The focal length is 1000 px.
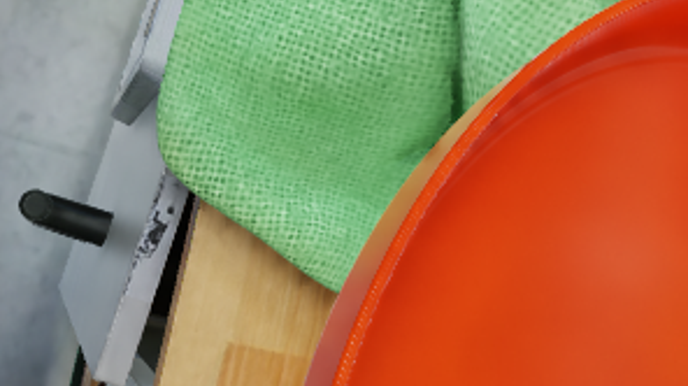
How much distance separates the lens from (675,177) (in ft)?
0.591

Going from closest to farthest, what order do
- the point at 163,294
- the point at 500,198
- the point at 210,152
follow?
the point at 500,198 → the point at 210,152 → the point at 163,294

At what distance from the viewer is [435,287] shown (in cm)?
15.1

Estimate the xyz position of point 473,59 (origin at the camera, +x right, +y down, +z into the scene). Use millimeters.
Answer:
(32, -33, 252)

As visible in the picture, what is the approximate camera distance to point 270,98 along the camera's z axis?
0.898 feet

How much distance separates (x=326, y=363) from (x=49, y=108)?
74.5 centimetres

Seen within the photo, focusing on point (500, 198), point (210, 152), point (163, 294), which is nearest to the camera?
point (500, 198)

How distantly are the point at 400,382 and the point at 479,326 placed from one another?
0.055 feet

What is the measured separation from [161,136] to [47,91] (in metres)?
0.595

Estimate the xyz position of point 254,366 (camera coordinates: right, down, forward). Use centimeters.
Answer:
(-2.6, 5.0, 28.2)

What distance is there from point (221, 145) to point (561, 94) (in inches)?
4.95

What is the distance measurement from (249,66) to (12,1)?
2.013 feet

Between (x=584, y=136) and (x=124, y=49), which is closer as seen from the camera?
(x=584, y=136)

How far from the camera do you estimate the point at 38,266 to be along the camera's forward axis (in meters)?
0.817

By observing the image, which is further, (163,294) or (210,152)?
(163,294)

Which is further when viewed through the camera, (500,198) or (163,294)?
(163,294)

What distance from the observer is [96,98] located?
837 millimetres

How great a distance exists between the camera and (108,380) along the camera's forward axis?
28.4cm

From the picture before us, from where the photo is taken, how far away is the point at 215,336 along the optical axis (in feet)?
0.916

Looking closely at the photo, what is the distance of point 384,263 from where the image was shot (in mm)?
124

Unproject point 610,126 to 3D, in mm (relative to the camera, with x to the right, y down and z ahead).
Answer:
(45, -11, 171)

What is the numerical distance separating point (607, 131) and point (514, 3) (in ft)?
0.299

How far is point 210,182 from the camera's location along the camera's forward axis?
26.8 centimetres
